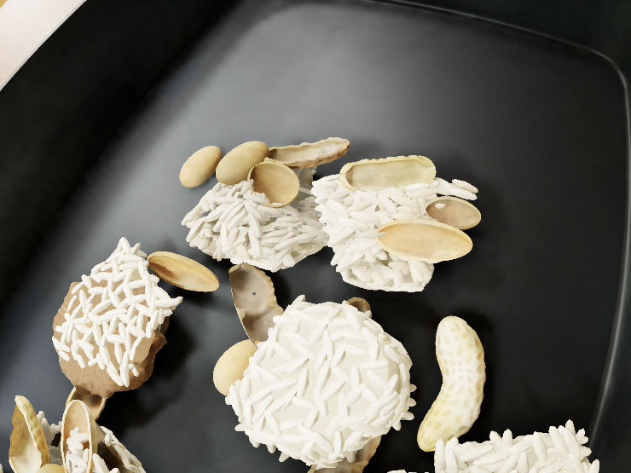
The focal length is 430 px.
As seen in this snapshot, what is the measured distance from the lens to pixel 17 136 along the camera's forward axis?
10.6cm

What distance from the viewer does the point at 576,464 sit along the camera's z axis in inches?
2.46

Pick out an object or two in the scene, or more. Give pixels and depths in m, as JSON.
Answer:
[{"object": "peanut shell", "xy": [454, 405], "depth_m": 0.081}, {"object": "pistachio shell", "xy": [178, 266], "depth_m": 0.105}]

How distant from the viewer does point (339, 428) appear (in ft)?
0.240

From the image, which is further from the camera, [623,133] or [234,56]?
[234,56]

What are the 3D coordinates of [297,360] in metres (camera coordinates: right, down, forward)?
(-0.003, 0.023, 0.079)

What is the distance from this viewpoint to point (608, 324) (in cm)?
8.9

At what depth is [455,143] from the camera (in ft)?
0.385

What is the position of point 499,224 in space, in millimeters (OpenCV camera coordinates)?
(47, -3, 105)

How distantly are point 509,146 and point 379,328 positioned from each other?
0.222ft

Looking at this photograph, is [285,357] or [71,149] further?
[71,149]

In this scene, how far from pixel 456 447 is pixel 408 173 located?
0.061 meters

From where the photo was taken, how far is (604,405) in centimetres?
8.0

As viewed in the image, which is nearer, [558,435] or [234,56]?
[558,435]

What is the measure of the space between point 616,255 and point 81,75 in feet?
0.555

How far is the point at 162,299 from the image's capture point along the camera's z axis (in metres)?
0.096

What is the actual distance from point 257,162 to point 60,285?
70 mm

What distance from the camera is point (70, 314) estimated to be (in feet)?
0.318
